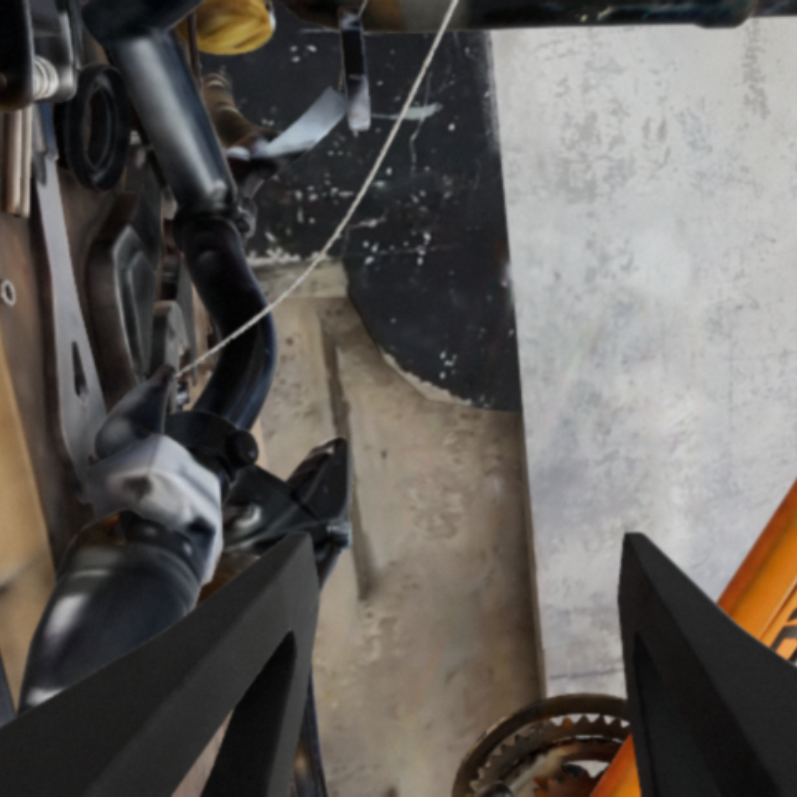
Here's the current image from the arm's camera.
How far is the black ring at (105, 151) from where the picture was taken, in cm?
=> 30.6 centimeters.
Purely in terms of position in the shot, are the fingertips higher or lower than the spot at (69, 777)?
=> Higher.
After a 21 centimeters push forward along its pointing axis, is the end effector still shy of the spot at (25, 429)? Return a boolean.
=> False
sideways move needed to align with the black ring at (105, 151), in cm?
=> 14.7 centimeters to the left.
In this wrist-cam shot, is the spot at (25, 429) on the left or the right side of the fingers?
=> Left.
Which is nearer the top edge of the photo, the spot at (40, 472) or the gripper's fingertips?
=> The spot at (40, 472).
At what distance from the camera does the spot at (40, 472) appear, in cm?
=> 23.9 centimeters.
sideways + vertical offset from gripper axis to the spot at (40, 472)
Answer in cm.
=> 13.3 centimeters to the left, 5.6 centimeters down.
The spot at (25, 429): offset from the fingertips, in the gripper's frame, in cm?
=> 13.4 centimeters to the left, 4.1 centimeters down, 10.2 centimeters forward.
